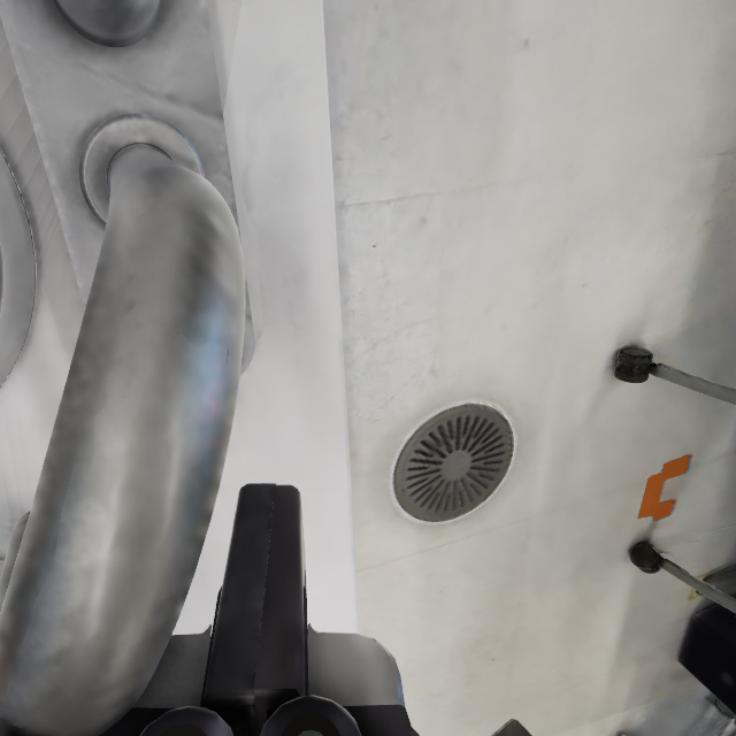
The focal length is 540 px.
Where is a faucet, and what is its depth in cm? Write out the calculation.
Pixel: (48, 636)
Edges: (48, 447), (217, 494)
Span in pixels = √((217 - 48)² + (494 - 447)²) = 175 px
Real span ≈ 1.8 cm
Distance = focal length × real span / span in pixels = 540 × 1.8 / 175 = 5.6 cm
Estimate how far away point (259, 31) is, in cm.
18.0
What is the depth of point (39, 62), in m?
0.153
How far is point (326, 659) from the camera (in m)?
0.072
